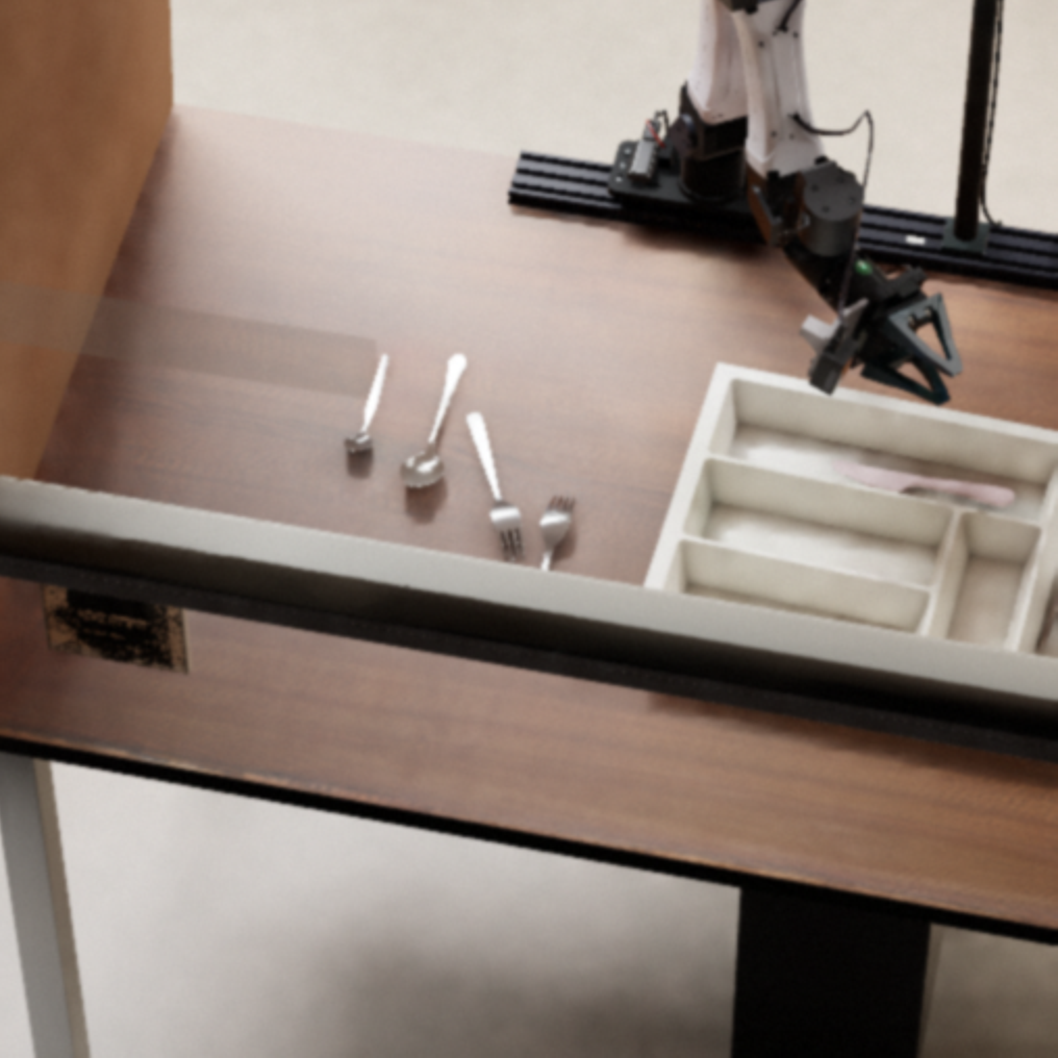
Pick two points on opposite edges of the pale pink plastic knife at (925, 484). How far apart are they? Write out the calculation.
Real size ≈ 17.0 cm
Edges: (835, 470), (1013, 499)
Size in the image = sqrt((1013 - 835)^2 + (499 - 470)^2) = 180 px
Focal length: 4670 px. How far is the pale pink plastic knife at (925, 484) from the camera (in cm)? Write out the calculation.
Distance = focal length * real size / size in the image = 4670 * 17.0 / 180 = 441.1 cm
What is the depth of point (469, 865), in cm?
503.7
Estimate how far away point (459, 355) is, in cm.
452.8
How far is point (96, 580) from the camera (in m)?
3.878
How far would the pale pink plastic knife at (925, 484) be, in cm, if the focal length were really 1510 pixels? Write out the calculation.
Distance = focal length * real size / size in the image = 1510 * 17.0 / 180 = 142.6 cm
